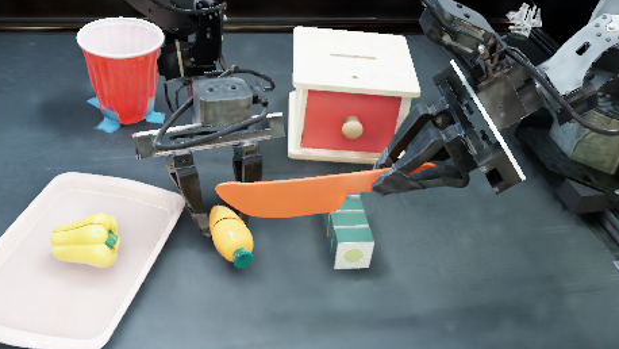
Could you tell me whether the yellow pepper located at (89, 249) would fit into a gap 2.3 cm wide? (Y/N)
N
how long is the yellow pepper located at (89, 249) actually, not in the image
about 5.4 cm
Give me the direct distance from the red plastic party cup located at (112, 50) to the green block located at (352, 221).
about 39.9 cm
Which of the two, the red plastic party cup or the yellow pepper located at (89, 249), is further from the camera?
the red plastic party cup
